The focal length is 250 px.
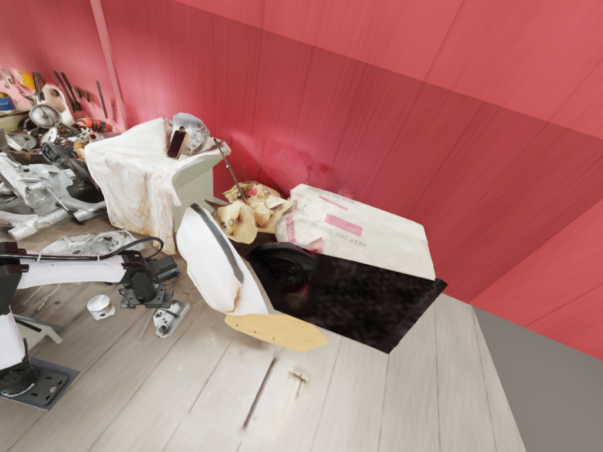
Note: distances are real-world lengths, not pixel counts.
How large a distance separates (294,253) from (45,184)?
111.7 centimetres

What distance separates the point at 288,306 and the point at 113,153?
2.965 feet

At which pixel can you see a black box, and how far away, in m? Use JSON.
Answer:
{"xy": [369, 301], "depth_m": 0.986}

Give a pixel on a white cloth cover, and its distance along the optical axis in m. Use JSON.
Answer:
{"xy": [133, 192], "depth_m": 1.051}

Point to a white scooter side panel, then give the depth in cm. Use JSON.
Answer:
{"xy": [199, 227], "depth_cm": 93.1}

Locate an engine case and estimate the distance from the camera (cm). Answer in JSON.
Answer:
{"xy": [21, 232], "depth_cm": 107.3}

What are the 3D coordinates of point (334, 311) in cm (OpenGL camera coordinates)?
(12.3, -32.2, -94.1)

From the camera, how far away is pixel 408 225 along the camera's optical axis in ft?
3.73

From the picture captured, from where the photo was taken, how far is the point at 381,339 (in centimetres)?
87.2

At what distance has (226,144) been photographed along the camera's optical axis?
4.089ft

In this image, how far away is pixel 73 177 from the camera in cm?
129.9

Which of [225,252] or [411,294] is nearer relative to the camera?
[225,252]

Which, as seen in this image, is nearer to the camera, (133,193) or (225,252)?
(225,252)

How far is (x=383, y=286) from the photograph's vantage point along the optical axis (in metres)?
1.04

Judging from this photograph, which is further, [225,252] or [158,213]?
[158,213]

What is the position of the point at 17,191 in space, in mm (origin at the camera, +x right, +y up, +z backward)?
(-1194, 145, -1053)

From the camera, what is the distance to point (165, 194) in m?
0.96

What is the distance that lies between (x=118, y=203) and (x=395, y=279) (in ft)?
4.16

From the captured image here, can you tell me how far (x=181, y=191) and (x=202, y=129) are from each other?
0.993 ft

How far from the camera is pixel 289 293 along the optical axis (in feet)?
3.19

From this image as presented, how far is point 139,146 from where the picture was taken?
111.9cm

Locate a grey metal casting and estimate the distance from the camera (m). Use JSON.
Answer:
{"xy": [169, 316], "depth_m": 0.955}
